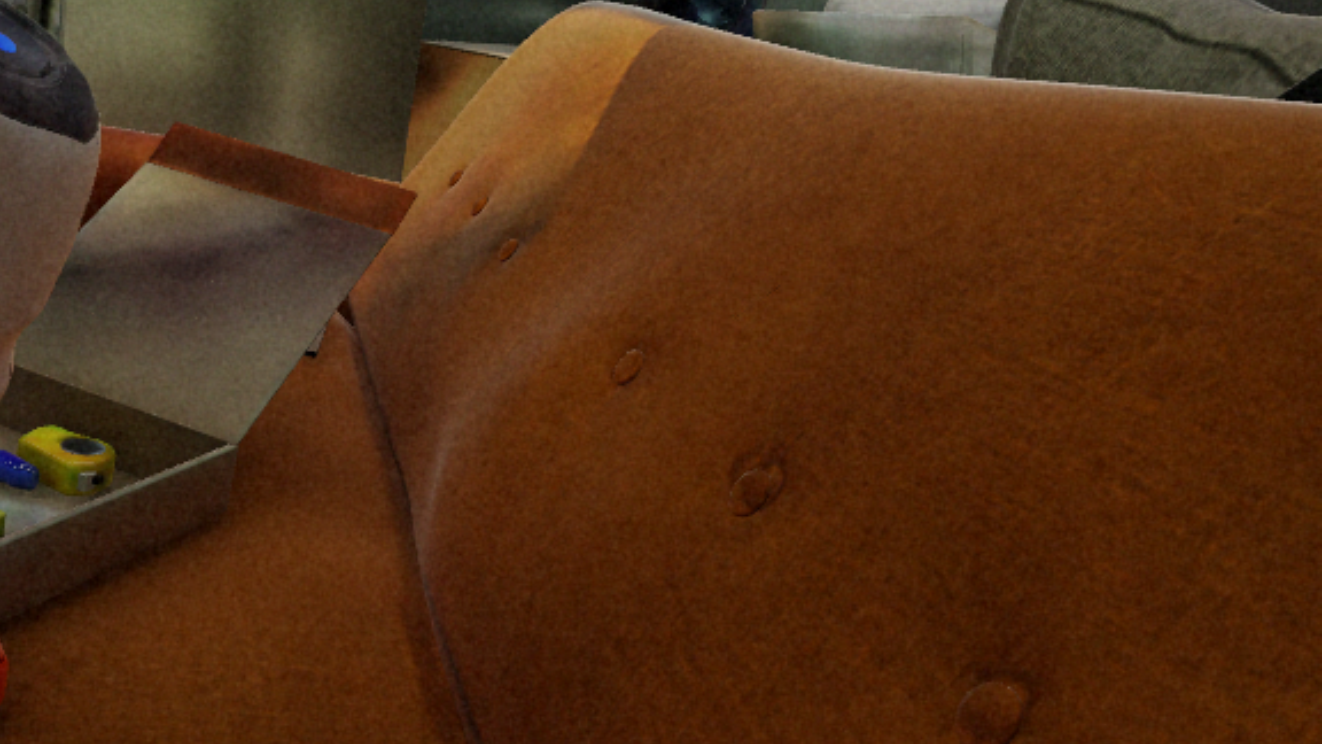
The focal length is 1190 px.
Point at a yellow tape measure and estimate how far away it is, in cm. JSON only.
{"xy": [74, 453], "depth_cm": 84.2}
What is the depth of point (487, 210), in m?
1.13
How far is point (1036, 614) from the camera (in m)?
0.37
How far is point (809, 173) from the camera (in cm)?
69.6
